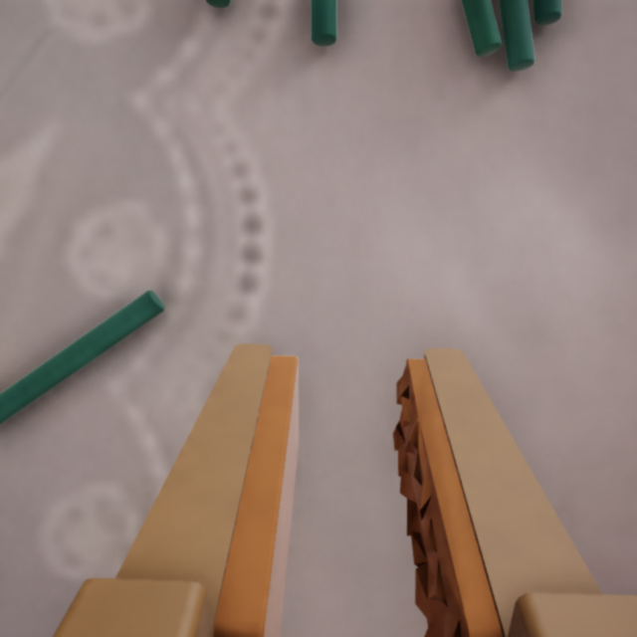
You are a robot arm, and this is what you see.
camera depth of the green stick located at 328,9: 4.2 inches
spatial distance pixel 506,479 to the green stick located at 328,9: 3.7 inches
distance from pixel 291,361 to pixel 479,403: 0.8 inches
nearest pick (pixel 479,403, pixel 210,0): pixel 479,403
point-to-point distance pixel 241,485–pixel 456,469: 0.7 inches
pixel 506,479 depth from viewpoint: 1.8 inches
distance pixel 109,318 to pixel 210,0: 2.5 inches
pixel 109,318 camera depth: 4.3 inches
